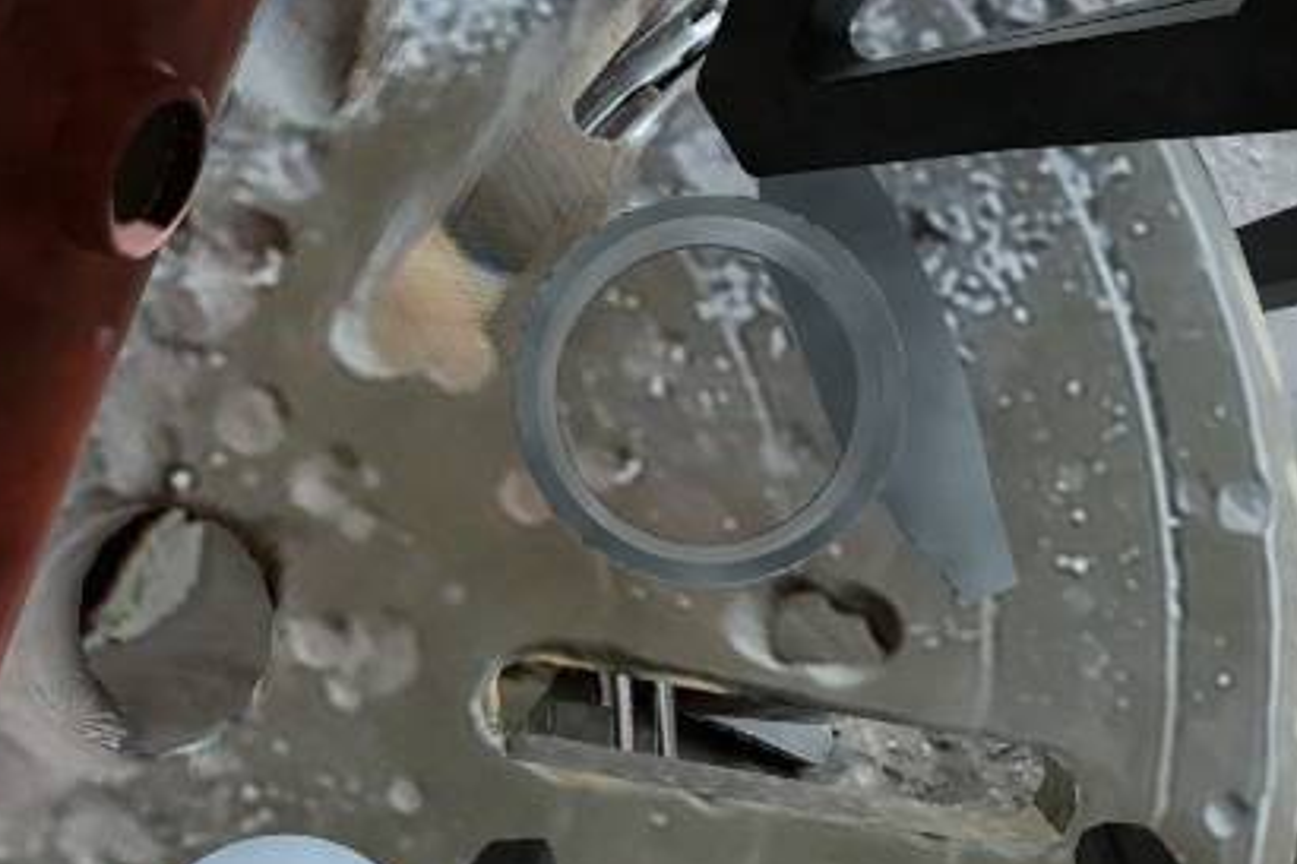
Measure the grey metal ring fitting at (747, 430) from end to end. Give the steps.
True span ≈ 3.9 cm
Opposite edges: (687, 193), (784, 572)
Span in the image = √((784 − 687)² + (572 − 193)²) = 391 px
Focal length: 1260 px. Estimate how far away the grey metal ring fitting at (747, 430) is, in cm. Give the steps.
Depth = focal length × true span ÷ span in the image = 1260 × 3.9 ÷ 391 = 12.6 cm
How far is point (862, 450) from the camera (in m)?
0.135
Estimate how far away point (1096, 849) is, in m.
0.092
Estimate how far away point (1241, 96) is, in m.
0.101
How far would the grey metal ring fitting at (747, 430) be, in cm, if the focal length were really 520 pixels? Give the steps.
Depth = focal length × true span ÷ span in the image = 520 × 3.9 ÷ 391 = 5.2 cm
